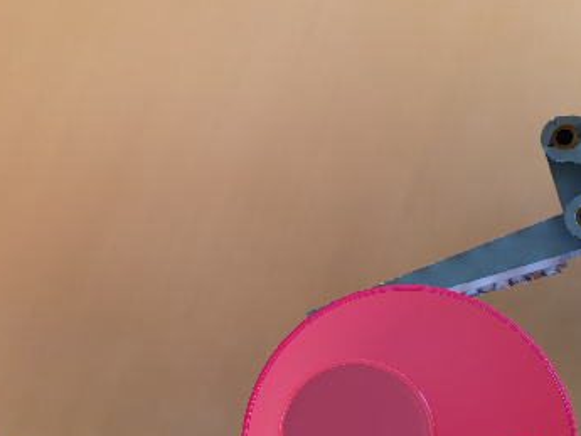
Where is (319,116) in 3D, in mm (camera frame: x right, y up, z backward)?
(12, 42, -364)

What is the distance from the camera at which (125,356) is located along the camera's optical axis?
1.101 ft

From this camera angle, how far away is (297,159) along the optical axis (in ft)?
1.178

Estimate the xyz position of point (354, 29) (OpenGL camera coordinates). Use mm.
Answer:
(27, 80, -374)

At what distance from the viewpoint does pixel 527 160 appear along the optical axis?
36.5cm

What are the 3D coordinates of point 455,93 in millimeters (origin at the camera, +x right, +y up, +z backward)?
(70, 52, -370)

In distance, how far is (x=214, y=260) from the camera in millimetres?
347

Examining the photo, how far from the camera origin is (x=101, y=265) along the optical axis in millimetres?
343

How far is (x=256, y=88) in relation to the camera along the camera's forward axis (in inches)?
14.36

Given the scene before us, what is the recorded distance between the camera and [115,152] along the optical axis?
355mm

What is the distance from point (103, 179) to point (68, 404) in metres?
0.095

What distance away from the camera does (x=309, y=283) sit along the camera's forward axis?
347 millimetres

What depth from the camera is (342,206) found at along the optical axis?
356 millimetres

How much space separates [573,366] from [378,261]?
0.299 ft
